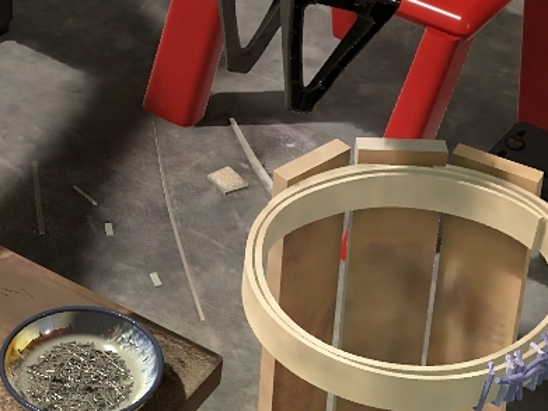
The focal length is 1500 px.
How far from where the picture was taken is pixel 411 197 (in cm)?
85.6

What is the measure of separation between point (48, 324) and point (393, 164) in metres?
0.239

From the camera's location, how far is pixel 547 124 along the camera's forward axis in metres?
1.327

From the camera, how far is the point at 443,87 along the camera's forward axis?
1123 millimetres

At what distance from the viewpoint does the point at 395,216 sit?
2.872 feet

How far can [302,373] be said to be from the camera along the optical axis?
73.8 cm

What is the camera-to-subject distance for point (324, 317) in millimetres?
909

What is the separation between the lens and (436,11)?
3.613ft

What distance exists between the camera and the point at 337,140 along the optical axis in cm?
86.0

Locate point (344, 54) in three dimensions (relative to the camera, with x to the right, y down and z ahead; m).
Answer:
(0.037, -0.079, 0.782)

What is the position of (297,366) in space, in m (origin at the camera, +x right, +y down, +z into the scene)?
(0.012, 0.079, 0.738)

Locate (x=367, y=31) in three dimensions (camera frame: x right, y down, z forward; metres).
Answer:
(0.049, -0.091, 0.785)

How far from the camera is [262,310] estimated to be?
746 millimetres
